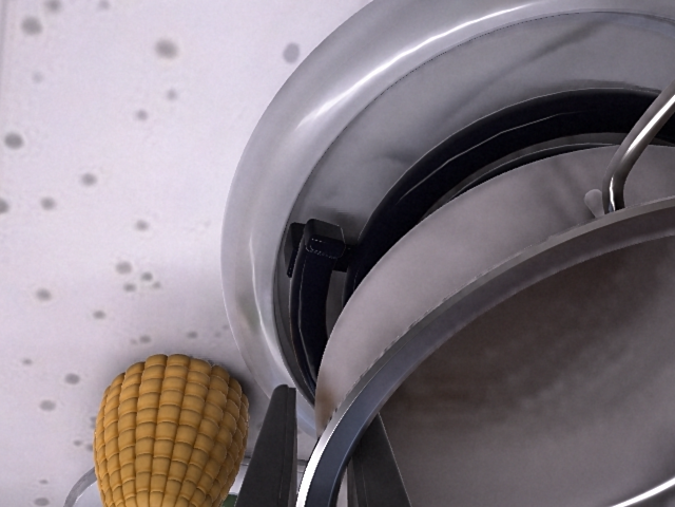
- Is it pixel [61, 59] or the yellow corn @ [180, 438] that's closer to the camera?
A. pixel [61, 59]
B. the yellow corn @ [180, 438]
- A
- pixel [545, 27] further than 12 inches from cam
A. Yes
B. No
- B
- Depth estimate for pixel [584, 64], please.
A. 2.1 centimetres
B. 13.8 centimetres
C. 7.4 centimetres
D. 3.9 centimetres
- B
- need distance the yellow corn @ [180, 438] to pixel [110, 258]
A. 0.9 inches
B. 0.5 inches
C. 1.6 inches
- C
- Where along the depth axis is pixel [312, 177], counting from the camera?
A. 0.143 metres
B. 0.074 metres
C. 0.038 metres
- A
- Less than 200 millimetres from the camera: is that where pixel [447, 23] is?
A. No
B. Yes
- B
